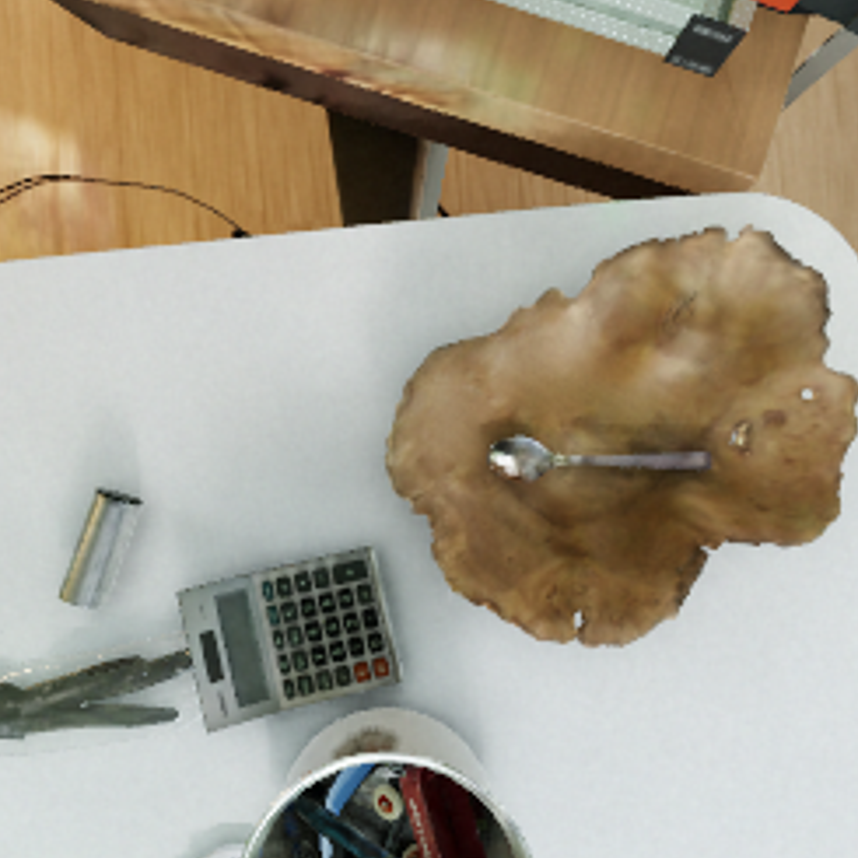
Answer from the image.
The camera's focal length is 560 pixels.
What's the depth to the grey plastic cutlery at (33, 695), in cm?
40 cm
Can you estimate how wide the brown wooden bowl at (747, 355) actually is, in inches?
8 in
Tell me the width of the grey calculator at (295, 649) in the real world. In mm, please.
141 mm
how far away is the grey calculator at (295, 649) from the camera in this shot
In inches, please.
16 in
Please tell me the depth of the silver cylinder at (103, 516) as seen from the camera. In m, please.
0.39 m
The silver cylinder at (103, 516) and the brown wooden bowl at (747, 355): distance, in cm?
46 cm
